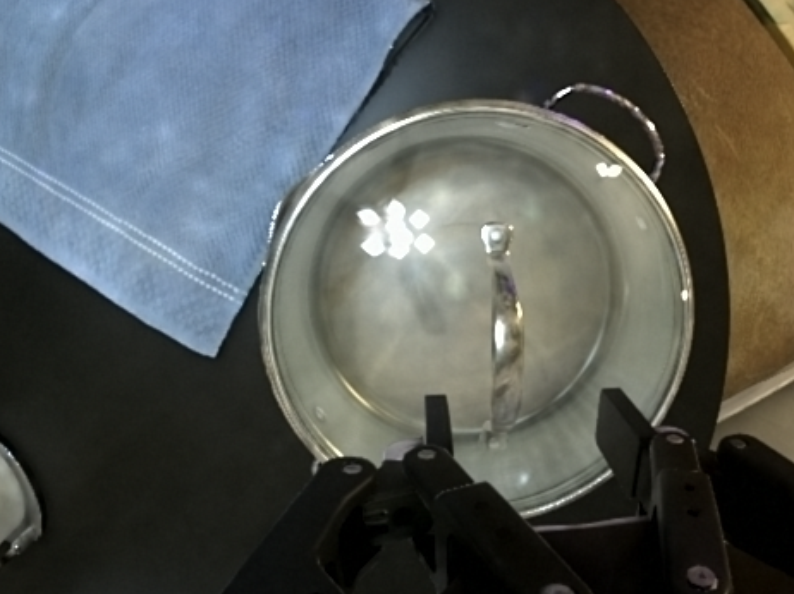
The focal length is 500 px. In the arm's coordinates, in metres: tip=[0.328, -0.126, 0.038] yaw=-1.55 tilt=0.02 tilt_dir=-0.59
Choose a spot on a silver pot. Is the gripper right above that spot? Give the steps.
Silver pot: at (619, 98)
Going straight down, the gripper lands at: (503, 372)
Gap right in the image ≈ 0.084 m
Gap up in the image ≈ 0.132 m
Image right, in the arm's axes = (cos(yaw), sin(yaw)) = (cos(-1.55), sin(-1.55)) = (0.021, -1.000)
Image up, in the arm's axes = (-sin(yaw), cos(yaw)) = (1.000, 0.021)
Move = gap right * image right + gap up * image up = 0.084 * (0.021, -1.000) + 0.132 * (1.000, 0.021) = (0.134, -0.081) m
Target = tip + move = (0.328, -0.126) + (0.134, -0.081) = (0.462, -0.207) m
Length of the move = sqrt(0.134^2 + (-0.081)^2) = 0.157 m
Lined up (within 0.02 m)? 0.157 >= 0.02, so no
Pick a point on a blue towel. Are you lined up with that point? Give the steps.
Blue towel: at (189, 72)
Going straight down, the gripper lands at: (503, 372)
Gap right in the image ≈ -0.205 m
Gap up in the image ≈ 0.189 m
Image right, in the arm's axes = (cos(yaw), sin(yaw)) = (cos(-1.55), sin(-1.55)) = (0.021, -1.000)
Image up, in the arm's axes = (-sin(yaw), cos(yaw)) = (1.000, 0.021)
Move = gap right * image right + gap up * image up = -0.205 * (0.021, -1.000) + 0.189 * (1.000, 0.021) = (0.185, 0.209) m
Target = tip + move = (0.328, -0.126) + (0.185, 0.209) = (0.513, 0.083) m
Length of the move = sqrt(0.185^2 + 0.209^2) = 0.279 m
Lined up (within 0.02 m)? 0.279 >= 0.02, so no
